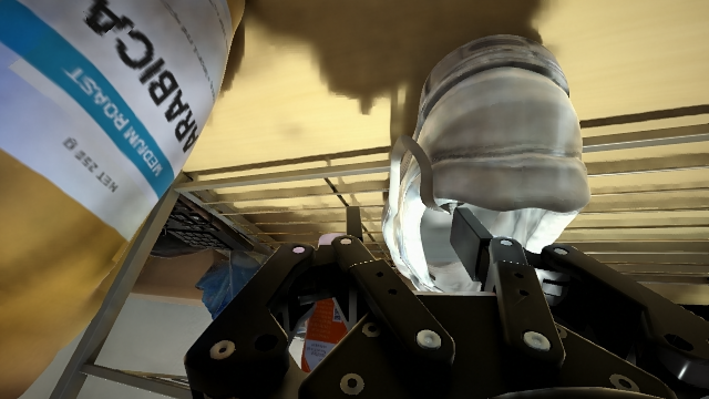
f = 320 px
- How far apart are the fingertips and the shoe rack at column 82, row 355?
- 12.9 inches, roughly.
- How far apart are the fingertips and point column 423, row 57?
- 4.5 inches, roughly.
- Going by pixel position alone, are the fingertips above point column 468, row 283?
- Yes.
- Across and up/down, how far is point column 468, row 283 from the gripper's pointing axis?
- The gripper should go 2.2 inches right and 2.6 inches down.
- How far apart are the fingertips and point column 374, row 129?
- 5.1 inches, roughly.
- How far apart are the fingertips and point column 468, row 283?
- 3.6 inches, roughly.
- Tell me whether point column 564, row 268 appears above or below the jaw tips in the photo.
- Point column 564, row 268 appears below the jaw tips in the photo.
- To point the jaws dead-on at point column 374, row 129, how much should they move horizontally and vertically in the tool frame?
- To line the gripper up with point column 374, row 129 in its own frame, it should move 0.3 inches left and 1.2 inches up.
